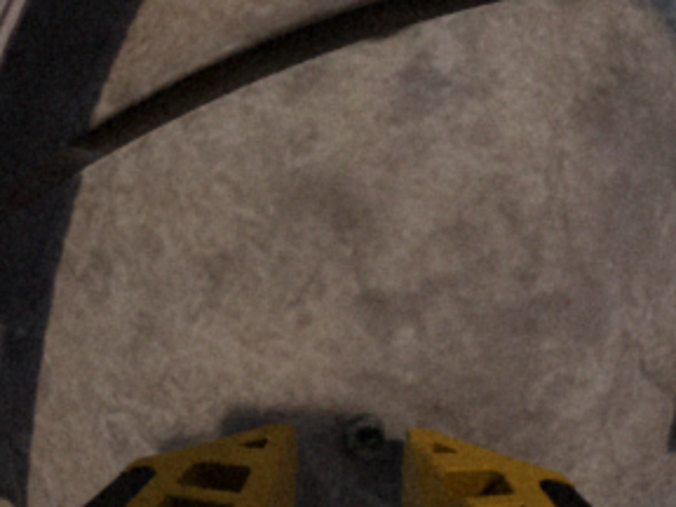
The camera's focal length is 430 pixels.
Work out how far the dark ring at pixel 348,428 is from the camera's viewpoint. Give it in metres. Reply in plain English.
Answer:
I'd estimate 0.097 metres.
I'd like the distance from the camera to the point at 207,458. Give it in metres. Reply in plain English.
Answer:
That's 0.067 metres.
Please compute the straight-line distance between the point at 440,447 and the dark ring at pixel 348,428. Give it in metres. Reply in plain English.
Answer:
Close to 0.027 metres.
